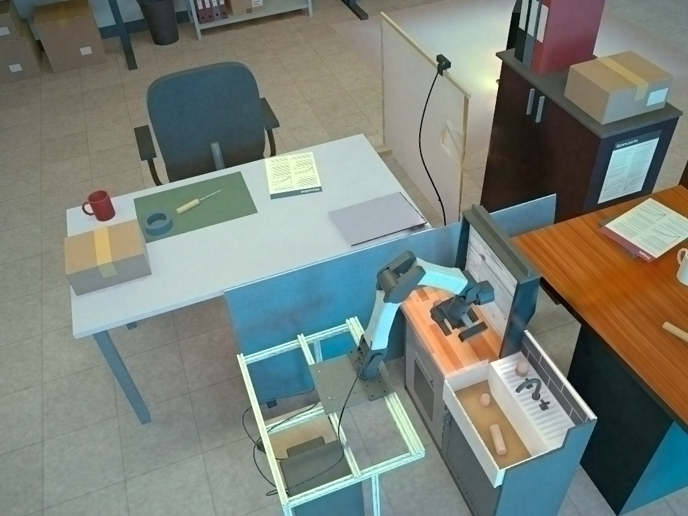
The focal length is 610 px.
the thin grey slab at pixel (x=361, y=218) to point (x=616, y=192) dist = 1.05 m
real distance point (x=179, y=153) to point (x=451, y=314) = 1.44 m
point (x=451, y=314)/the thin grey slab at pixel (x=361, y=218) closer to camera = point (x=451, y=314)
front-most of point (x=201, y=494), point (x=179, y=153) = point (x=201, y=494)
